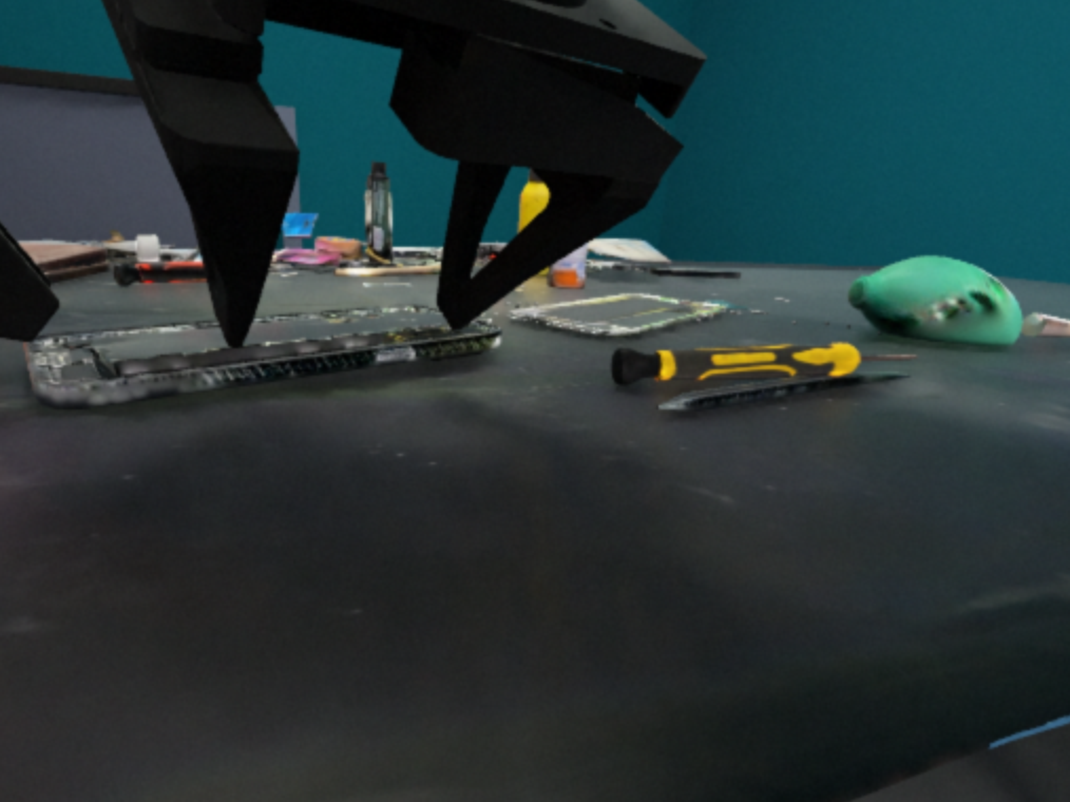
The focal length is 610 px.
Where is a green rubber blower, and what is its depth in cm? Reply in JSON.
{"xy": [935, 309], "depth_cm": 33.6}
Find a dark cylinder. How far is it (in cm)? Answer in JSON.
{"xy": [378, 188], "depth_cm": 59.7}
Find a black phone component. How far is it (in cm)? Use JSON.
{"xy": [271, 342], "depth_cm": 19.3}
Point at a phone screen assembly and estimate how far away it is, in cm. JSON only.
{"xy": [651, 311], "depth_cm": 39.1}
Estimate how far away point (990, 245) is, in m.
1.249
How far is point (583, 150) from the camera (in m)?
0.135
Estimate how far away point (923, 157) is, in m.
1.361
